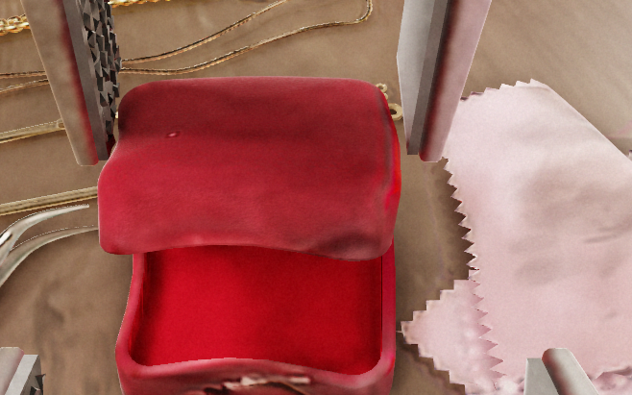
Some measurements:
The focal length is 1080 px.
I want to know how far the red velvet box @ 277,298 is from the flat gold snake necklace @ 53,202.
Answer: 6.0cm
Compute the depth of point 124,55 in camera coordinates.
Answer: 27.1cm
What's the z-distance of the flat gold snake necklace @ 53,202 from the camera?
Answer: 23.7cm
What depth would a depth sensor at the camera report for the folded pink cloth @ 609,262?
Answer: 22.1cm
